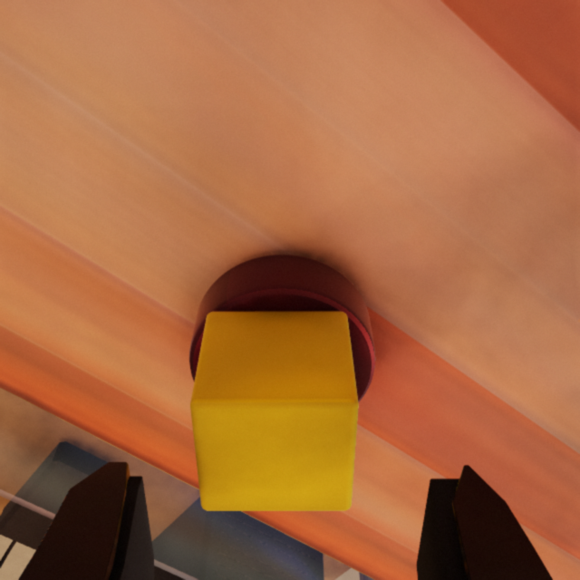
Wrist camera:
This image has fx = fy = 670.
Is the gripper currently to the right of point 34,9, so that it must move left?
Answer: Yes.
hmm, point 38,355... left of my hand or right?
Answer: Left.
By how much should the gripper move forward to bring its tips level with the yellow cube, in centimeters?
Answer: 2.2 cm.
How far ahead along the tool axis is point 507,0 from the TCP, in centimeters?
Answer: 5.8 cm.
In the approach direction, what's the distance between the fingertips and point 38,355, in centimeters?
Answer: 5.8 cm.
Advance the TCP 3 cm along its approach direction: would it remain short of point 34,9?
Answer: Yes.
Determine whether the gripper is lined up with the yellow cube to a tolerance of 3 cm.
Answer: Yes.
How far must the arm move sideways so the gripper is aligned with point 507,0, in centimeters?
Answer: 4.1 cm to the right.
